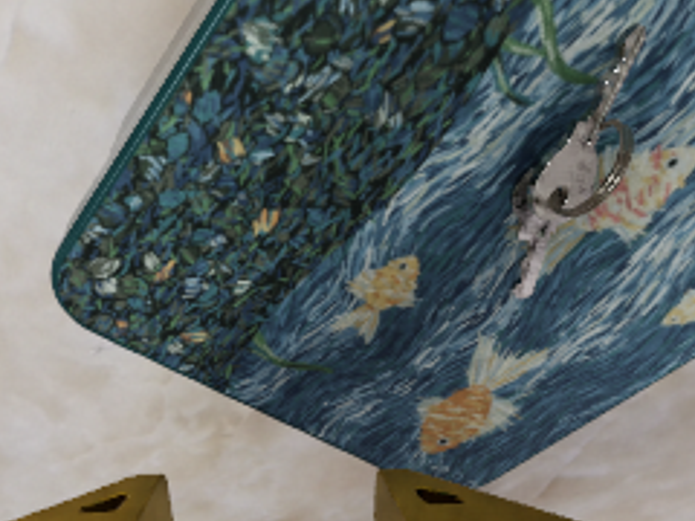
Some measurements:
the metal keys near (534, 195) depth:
3.9 in
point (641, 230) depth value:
4.6 in
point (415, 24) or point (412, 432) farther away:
point (412, 432)
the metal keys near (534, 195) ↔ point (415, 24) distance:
1.3 in
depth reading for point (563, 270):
4.7 in
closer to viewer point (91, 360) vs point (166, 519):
point (166, 519)
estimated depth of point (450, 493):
3.1 in
